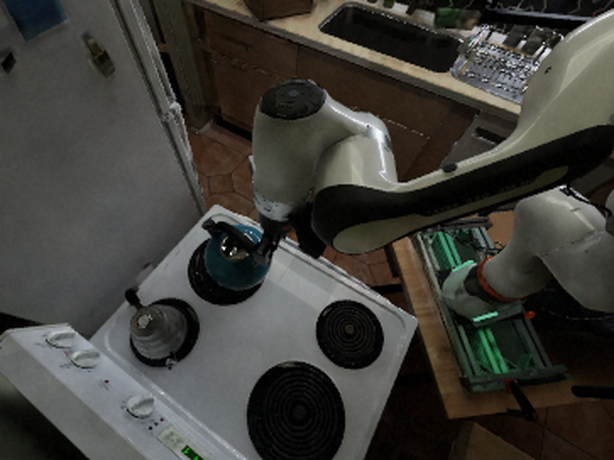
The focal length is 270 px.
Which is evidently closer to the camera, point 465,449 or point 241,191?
point 465,449

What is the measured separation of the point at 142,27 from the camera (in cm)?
68.4

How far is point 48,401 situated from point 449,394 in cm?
92.0

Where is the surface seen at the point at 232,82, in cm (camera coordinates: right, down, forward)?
(-56.4, -103.4, 196.6)

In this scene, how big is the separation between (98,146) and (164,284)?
1.371 ft

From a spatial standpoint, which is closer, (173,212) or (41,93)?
(41,93)

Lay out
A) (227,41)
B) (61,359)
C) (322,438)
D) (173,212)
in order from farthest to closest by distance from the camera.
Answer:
(227,41)
(173,212)
(322,438)
(61,359)

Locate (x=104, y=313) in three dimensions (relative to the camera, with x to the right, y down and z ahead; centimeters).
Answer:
(-81.8, 33.6, 95.3)

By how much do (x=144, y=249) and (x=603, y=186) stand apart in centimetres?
203.4

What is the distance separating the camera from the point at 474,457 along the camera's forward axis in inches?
25.93

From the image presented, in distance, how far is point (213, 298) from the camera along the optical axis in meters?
0.759

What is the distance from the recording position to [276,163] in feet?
1.052

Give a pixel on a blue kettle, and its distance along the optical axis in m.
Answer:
(215, 261), 0.714 m

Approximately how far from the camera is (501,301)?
72.8 cm

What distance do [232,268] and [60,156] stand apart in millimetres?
494

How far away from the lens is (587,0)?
1500 mm

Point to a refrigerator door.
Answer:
(175, 107)

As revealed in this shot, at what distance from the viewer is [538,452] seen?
1462 millimetres

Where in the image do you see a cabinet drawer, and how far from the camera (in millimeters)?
(239, 39), 1707 millimeters

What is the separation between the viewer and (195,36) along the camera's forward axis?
185.9cm
